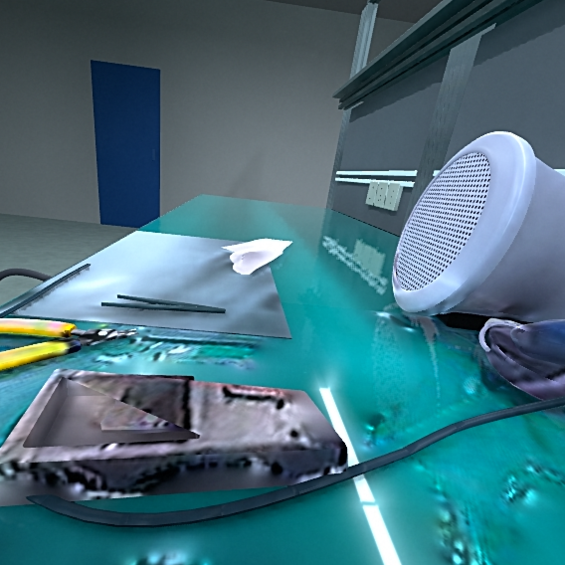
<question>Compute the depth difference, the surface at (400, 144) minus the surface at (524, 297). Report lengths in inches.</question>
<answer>35.4 inches.</answer>
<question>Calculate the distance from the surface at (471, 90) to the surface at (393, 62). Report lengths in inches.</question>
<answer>17.5 inches.</answer>
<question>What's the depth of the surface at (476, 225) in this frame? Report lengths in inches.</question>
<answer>13.1 inches.</answer>
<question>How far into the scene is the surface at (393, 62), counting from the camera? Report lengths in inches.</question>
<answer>49.5 inches.</answer>
